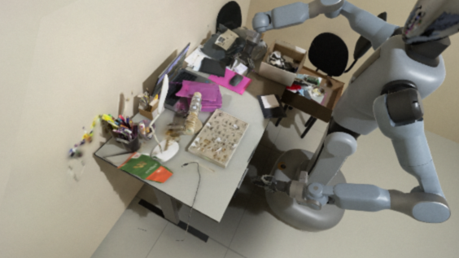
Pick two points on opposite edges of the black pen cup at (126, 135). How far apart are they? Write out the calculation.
Actual size: about 17.1 cm
Edge pixels: (119, 114), (132, 151)
Size in pixels = sqrt((132 - 119)^2 + (151 - 114)^2) = 39 px
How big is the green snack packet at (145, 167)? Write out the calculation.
Actual size: about 20.5 cm
Edge pixels: (127, 159), (169, 177)
Size in pixels = sqrt((169 - 127)^2 + (177 - 159)^2) = 46 px
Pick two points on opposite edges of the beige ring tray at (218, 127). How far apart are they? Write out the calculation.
Actual size: about 19.8 cm
Edge pixels: (201, 128), (236, 148)
Size in pixels = sqrt((236 - 201)^2 + (148 - 128)^2) = 40 px
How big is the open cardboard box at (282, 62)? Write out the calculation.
Actual size: about 25.2 cm
Edge pixels: (264, 55), (301, 69)
Size in pixels = sqrt((301 - 264)^2 + (69 - 55)^2) = 40 px
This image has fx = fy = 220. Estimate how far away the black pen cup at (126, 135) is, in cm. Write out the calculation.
Distance = focal length * actual size / size in pixels = 220 * 17.1 / 39 = 96.5 cm
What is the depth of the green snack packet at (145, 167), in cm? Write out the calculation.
Distance = focal length * actual size / size in pixels = 220 * 20.5 / 46 = 98.0 cm
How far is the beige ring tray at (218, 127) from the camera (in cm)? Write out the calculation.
Distance = focal length * actual size / size in pixels = 220 * 19.8 / 40 = 108.9 cm
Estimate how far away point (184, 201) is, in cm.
91.2
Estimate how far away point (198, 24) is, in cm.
143.7
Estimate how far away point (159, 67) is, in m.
1.220
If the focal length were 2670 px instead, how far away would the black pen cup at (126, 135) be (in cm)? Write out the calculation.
Distance = focal length * actual size / size in pixels = 2670 * 17.1 / 39 = 1170.7 cm
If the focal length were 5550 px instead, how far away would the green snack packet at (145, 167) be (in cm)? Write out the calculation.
Distance = focal length * actual size / size in pixels = 5550 * 20.5 / 46 = 2473.4 cm
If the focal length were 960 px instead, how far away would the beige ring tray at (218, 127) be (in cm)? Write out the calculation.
Distance = focal length * actual size / size in pixels = 960 * 19.8 / 40 = 475.2 cm
